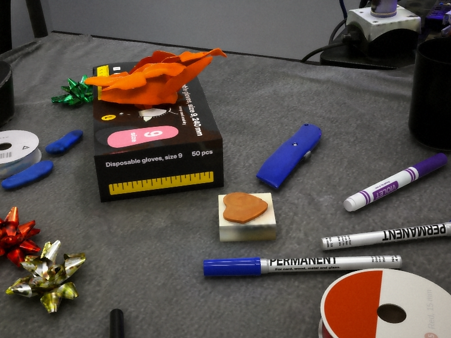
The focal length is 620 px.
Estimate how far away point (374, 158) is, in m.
0.68
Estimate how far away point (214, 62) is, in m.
0.95
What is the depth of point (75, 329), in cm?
48.8
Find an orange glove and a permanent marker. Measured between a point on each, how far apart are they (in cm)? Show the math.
Orange glove: pixel (133, 88), depth ≈ 66.8 cm
Permanent marker: pixel (319, 265), depth ≈ 51.6 cm
Gap across the image ≈ 23.6 cm
Depth gap = 66.8 - 51.6 = 15.2 cm
Total distance = √(gap across the image² + depth gap²) = √(23.6² + 15.2²) = 28.1 cm
